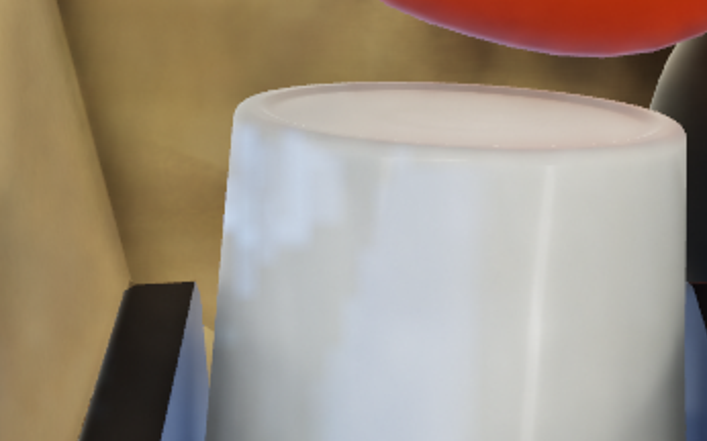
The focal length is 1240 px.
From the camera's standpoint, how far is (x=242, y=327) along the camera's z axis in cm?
9.7

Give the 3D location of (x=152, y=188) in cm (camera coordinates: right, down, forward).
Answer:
(-2.6, -0.4, 16.3)

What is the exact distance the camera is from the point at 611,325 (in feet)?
0.29

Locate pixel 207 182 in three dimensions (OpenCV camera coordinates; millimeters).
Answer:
(-19, -5, 162)

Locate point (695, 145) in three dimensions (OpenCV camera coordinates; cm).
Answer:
(3.3, -0.7, 11.7)

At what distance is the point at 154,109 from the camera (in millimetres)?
157

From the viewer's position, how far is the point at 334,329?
0.09 m

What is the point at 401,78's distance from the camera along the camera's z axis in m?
0.15

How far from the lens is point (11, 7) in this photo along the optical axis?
5.28 inches

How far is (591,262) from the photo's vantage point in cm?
8.8

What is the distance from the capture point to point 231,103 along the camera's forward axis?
156mm

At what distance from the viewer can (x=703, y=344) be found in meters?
0.10
